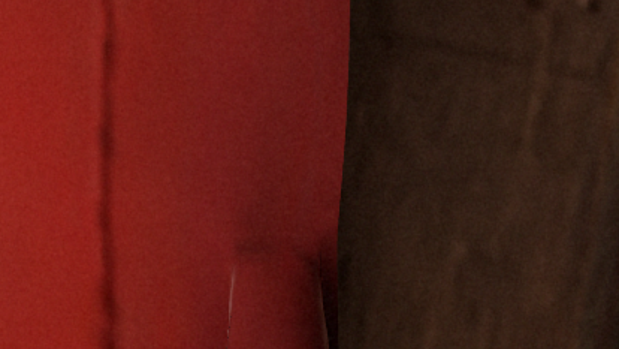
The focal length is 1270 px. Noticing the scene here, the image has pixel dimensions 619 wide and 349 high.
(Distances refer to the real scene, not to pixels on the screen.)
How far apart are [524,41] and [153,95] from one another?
6.3 cm

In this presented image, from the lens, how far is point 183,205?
4.93 inches

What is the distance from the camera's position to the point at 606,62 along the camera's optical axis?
0.172 metres

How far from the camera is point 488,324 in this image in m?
0.176

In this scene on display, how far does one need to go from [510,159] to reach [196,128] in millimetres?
61

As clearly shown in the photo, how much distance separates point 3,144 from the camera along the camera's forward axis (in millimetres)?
140

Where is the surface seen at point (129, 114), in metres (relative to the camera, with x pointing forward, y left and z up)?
(0.130, 0.018, 0.006)

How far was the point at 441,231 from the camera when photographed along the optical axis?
175 millimetres

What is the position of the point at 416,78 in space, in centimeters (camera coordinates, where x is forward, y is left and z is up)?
(17.2, -1.4, 1.3)

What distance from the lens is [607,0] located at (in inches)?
6.71

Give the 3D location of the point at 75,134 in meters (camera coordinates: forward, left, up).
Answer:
(0.134, 0.025, 0.004)

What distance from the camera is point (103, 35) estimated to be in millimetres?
131

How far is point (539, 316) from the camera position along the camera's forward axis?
176 mm

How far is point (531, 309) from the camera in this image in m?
0.176
